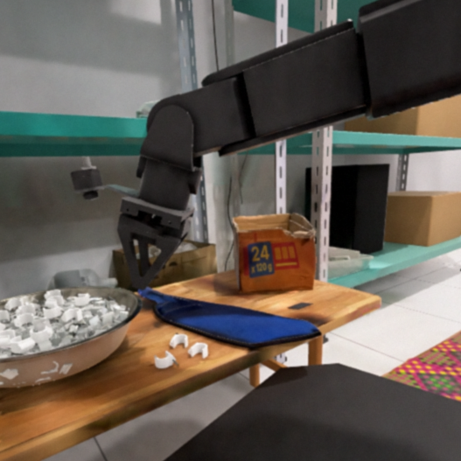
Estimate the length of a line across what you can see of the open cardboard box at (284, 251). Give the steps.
Physical size ~ 16.1 cm
Edge pixels: (233, 255), (315, 250)
Apparent size = sqrt((315 - 233)**2 + (255 - 250)**2) = 82 px
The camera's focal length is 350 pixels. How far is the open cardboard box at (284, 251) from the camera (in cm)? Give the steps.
Depth = focal length * physical size / apparent size = 350 * 16.1 / 82 = 68.7 cm
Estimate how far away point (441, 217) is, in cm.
156.5
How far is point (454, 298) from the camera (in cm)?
144.7
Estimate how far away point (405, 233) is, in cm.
161.2
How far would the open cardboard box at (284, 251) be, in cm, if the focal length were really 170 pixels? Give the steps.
Depth = focal length * physical size / apparent size = 170 * 16.1 / 82 = 33.4 cm
